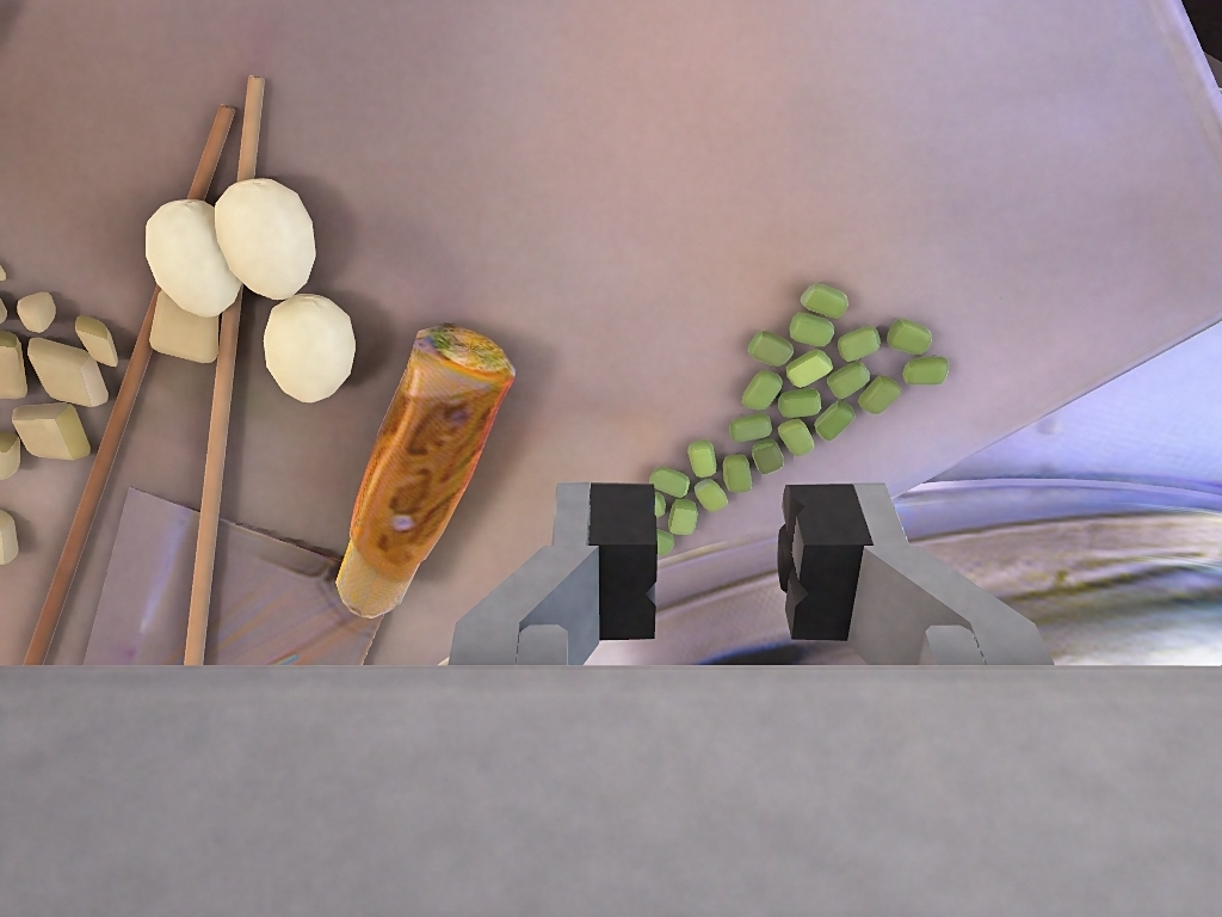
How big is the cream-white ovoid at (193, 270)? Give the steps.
Physical span ≈ 3.0 cm
Endpoints: (169, 203), (211, 316)
Span in the image = √((211 - 169)² + (316 - 203)²) = 121 px
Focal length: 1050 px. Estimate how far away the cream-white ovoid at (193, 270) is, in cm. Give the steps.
Depth = focal length · physical span / span in the image = 1050 · 3.0 / 121 = 26.0 cm
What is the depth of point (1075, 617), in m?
0.327
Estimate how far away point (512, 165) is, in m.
0.267
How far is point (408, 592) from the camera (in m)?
0.353
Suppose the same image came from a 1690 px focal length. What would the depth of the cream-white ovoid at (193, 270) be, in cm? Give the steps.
Depth = focal length · physical span / span in the image = 1690 · 3.0 / 121 = 41.9 cm
